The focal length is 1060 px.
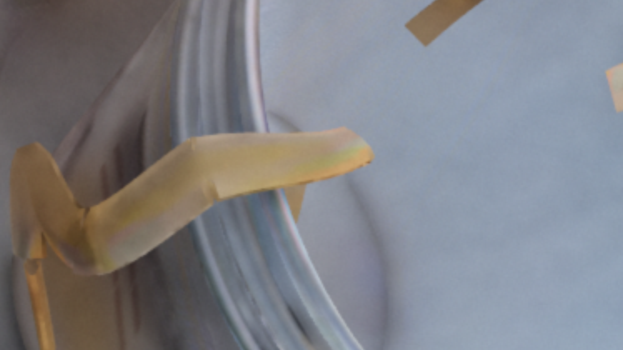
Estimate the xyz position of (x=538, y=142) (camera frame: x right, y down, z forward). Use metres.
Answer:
(0.134, -0.019, 0.628)

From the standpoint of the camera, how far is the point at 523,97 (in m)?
0.63

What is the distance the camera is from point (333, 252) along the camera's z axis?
2.454ft

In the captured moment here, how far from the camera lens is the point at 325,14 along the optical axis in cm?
64.6

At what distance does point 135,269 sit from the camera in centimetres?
45.2

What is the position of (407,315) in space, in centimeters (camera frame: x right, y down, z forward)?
(6.6, 9.7, 73.3)

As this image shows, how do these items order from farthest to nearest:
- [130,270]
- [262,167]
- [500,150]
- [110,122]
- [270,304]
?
1. [500,150]
2. [110,122]
3. [130,270]
4. [270,304]
5. [262,167]

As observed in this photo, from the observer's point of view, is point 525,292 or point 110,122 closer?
point 110,122

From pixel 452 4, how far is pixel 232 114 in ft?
0.68

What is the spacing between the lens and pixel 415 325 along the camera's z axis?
720 millimetres

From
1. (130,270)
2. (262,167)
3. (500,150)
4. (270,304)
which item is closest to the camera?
(262,167)

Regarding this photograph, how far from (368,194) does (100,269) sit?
0.44 meters

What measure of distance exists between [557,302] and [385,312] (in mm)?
176

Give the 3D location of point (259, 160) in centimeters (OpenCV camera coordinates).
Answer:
(-1.6, -0.4, 32.2)

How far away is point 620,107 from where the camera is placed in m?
0.52

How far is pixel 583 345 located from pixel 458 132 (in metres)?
0.17

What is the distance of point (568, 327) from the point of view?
0.58 metres

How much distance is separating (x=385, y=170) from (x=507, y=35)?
16.2 cm

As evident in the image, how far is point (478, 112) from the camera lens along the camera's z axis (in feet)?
2.15

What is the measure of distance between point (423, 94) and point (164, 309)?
0.29 metres

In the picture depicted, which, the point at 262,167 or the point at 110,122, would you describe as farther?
the point at 110,122

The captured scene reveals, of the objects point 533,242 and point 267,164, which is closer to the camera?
point 267,164

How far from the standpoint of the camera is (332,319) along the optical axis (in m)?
0.33
